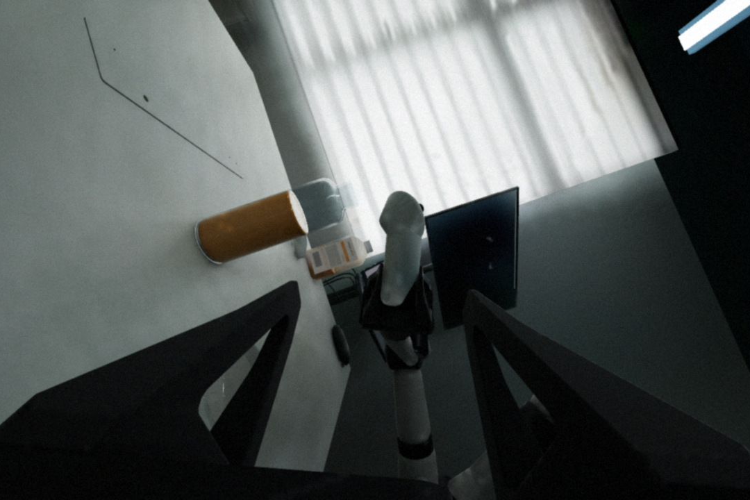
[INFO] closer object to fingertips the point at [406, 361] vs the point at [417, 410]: The point at [406, 361]
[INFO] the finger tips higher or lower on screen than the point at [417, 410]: Higher
